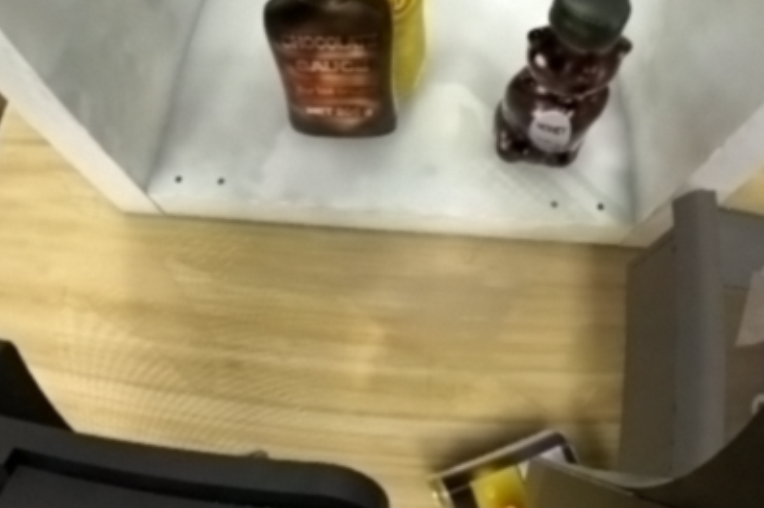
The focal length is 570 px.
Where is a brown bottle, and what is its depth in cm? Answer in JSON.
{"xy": [326, 41], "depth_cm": 28.1}
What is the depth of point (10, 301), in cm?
36.9
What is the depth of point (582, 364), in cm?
36.6
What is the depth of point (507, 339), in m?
0.372
